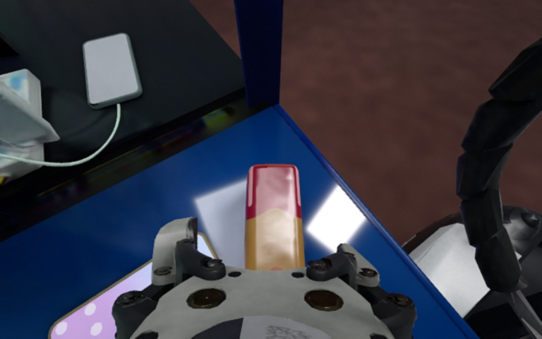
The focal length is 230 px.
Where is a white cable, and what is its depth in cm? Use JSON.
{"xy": [10, 157], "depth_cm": 21.4}
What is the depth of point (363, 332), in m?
0.063
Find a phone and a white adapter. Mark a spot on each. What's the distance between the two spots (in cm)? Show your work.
Phone: pixel (103, 84), depth ≈ 35.6 cm
White adapter: pixel (12, 131), depth ≈ 25.6 cm
Offset across the image ≈ 9.2 cm
Depth offset = 35.6 − 25.6 = 10.0 cm
Distance = √(offset across the image² + depth offset²) = √(9.2² + 10.0²) = 13.6 cm
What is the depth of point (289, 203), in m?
0.217
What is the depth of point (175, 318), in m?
0.067
